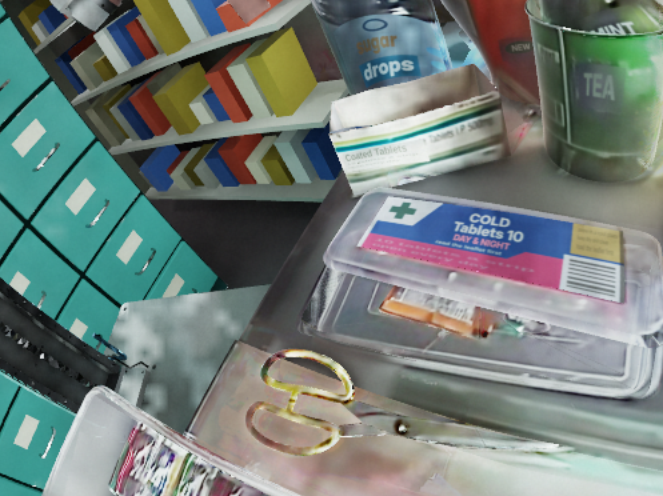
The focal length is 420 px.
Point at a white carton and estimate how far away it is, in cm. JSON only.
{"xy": [462, 116], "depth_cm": 32.0}
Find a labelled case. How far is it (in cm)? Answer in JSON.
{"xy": [399, 227], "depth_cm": 30.2}
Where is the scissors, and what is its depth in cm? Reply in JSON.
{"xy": [383, 420], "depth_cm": 24.2}
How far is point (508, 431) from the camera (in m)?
0.22
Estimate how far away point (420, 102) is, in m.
0.37
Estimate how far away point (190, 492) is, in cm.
19.3
